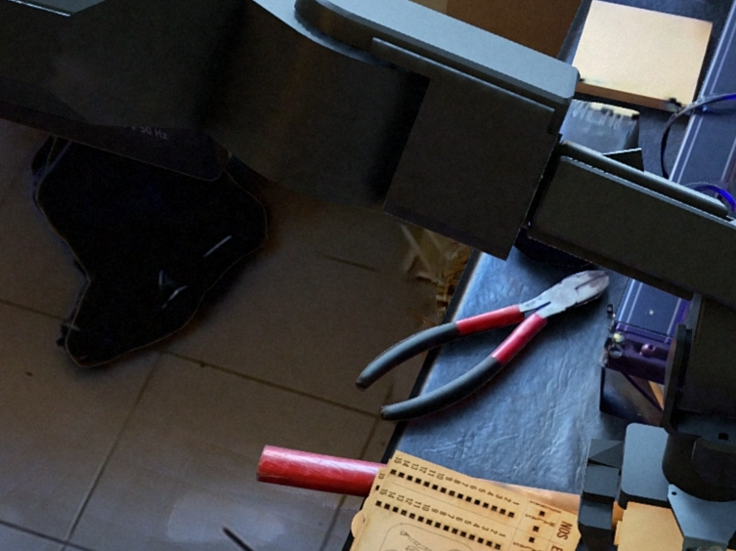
[INFO] the small wooden box located at <665, 56>-pixel <21, 21> closer to camera: Pixel <21, 21>.
[INFO] pixel <655, 139> camera distance: 1.67 metres.
[INFO] the small wooden box located at <665, 56> distance from the red cylinder located at <344, 478>: 0.43 metres.
[INFO] depth of the red cylinder located at <344, 478>: 1.50 metres.
